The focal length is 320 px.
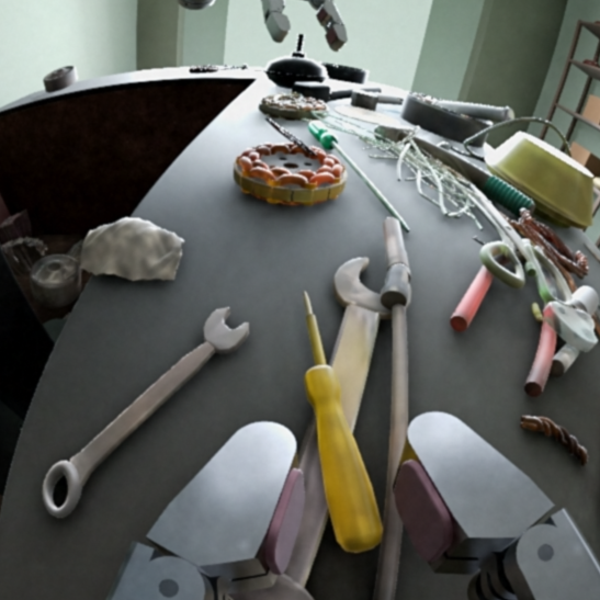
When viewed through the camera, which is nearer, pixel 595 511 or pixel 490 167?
pixel 595 511

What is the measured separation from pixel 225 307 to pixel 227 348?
0.033 meters

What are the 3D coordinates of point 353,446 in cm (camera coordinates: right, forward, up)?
(2.1, 11.3, -5.7)

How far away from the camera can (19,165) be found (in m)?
1.069

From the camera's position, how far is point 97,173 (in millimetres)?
1184

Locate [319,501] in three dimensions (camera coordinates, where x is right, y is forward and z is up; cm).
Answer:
(0.7, 10.8, -7.9)

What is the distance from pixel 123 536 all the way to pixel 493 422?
0.188 m

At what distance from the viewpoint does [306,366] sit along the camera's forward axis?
0.160m

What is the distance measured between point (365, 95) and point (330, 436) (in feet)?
2.509

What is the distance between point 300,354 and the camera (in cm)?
16.5

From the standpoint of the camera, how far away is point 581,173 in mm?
307

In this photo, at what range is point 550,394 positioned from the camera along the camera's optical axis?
159 mm

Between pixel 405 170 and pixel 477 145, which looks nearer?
pixel 405 170

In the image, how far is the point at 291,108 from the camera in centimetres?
47.3

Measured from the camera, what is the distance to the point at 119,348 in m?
0.152

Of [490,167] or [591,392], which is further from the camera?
[490,167]

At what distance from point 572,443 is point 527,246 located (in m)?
0.194
